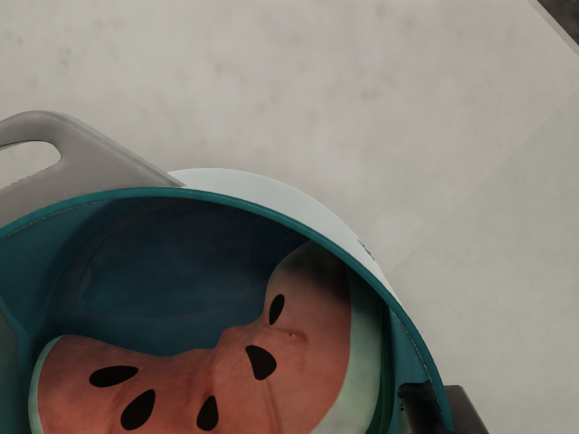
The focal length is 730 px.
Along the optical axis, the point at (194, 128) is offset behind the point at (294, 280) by 2.2 inches.
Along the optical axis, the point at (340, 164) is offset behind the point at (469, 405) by 3.4 inches.
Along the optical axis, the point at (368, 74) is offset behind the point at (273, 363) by 2.3 inches.
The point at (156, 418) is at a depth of 7.0 inches.
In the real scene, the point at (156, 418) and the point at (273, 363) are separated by 1.3 inches, point to point.
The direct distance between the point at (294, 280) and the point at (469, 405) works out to 2.0 inches.
